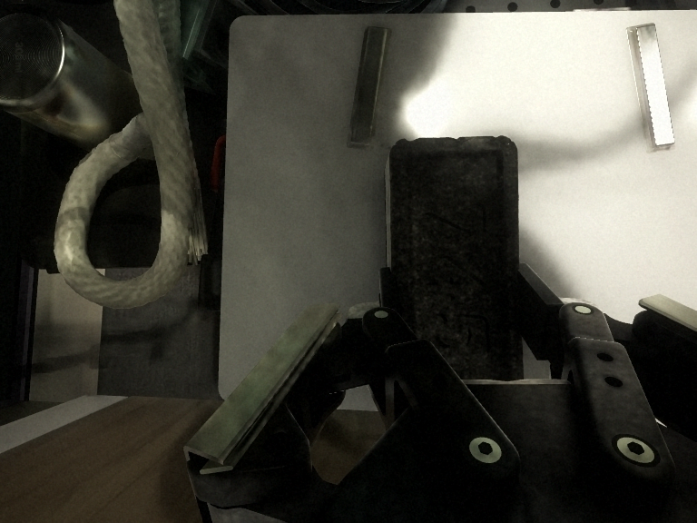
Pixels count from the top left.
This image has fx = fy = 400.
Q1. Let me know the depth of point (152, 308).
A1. It's 114.3 centimetres away.

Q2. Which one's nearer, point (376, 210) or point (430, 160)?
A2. Point (430, 160) is in front.

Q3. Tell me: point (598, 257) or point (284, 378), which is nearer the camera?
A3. Point (284, 378) is closer to the camera.

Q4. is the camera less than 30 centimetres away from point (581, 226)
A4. yes

